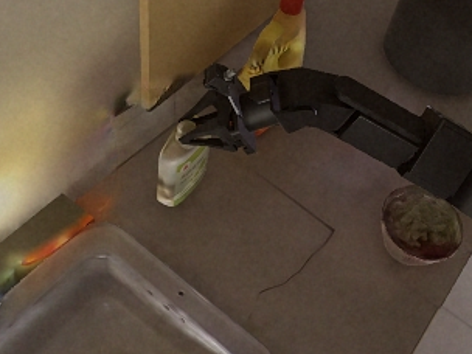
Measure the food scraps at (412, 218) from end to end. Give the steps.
Physical size ≈ 12.6 cm
Endpoints: (392, 198), (448, 254)
Size in pixels = √((448 - 392)² + (254 - 198)²) = 79 px
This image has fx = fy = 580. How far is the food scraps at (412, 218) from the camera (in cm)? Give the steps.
Depth = focal length · physical size / size in pixels = 580 · 12.6 / 79 = 92.5 cm
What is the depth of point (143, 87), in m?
0.901
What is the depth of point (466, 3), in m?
1.067
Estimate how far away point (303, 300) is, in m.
0.914
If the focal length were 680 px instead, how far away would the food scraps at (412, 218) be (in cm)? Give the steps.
Depth = focal length · physical size / size in pixels = 680 · 12.6 / 79 = 108.5 cm
